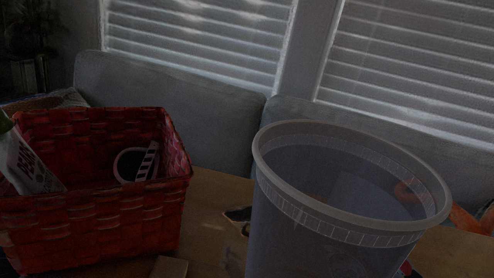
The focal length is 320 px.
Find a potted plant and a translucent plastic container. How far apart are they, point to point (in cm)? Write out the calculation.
Potted plant: pixel (14, 39), depth ≈ 149.5 cm
Translucent plastic container: pixel (343, 226), depth ≈ 14.8 cm
Offset in the image plane ≈ 125.7 cm
Depth offset = 149.5 - 14.8 = 134.7 cm
Straight-line distance = √(offset in the image plane² + depth offset²) = √(125.7² + 134.7²) = 184.2 cm
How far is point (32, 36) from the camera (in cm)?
152.3
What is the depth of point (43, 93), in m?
1.229
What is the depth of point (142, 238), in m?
0.259
